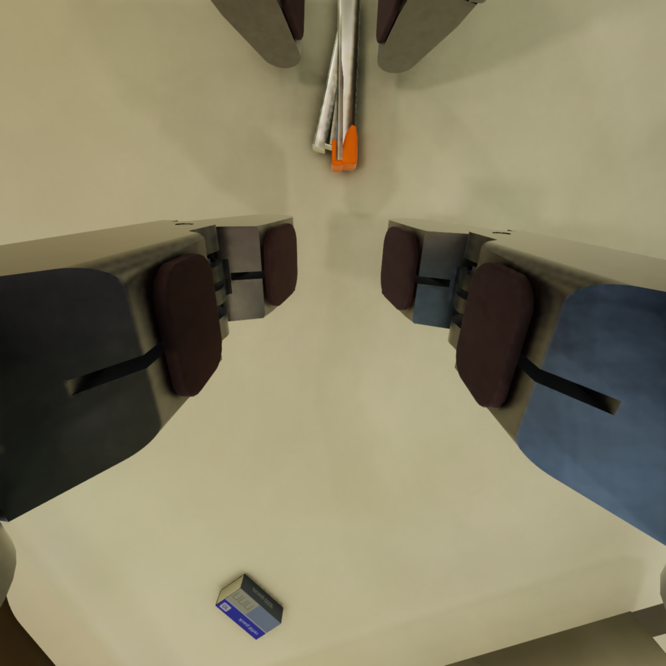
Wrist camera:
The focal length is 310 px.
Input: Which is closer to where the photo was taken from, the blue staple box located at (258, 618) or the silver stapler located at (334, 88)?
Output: The silver stapler.
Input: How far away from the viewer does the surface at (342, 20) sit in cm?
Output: 18.2 cm.
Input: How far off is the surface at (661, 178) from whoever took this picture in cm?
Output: 21.6 cm.
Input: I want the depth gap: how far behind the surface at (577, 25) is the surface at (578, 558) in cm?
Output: 9.6 cm.
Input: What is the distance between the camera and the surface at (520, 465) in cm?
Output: 26.8 cm.
